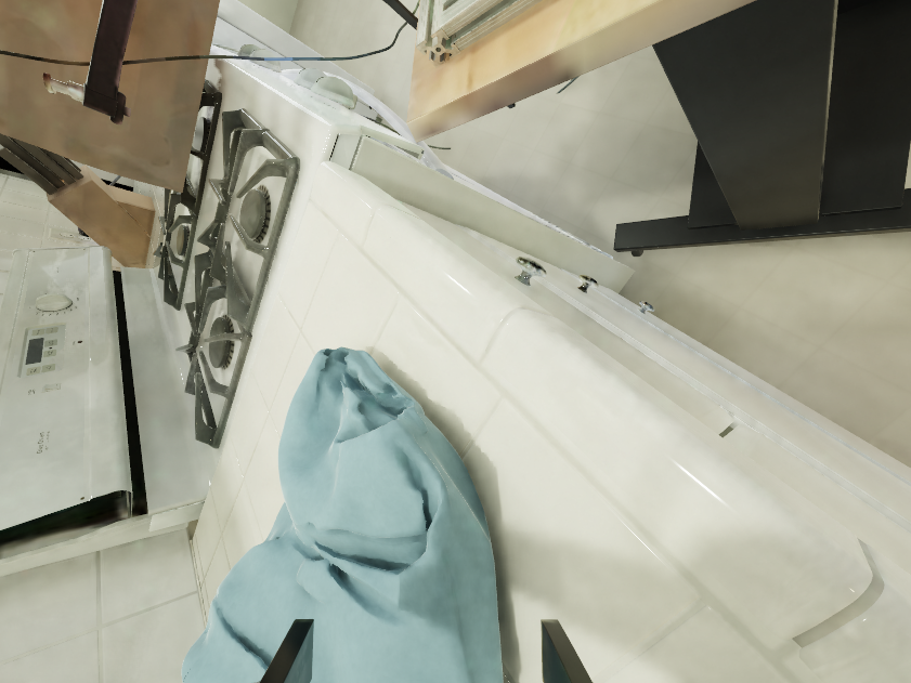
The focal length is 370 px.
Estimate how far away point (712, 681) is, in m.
0.134
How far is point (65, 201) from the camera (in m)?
0.937
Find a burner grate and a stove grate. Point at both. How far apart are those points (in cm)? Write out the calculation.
Burner grate: pixel (288, 162), depth ≈ 40.8 cm
Stove grate: pixel (212, 436), depth ≈ 58.2 cm
Offset in the image plane ≈ 39.5 cm
Depth offset = 58.2 − 40.8 = 17.4 cm
Distance = √(offset in the image plane² + depth offset²) = √(39.5² + 17.4²) = 43.2 cm
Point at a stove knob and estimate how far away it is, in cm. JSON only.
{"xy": [332, 83], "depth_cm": 48.7}
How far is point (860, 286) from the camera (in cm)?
71.7
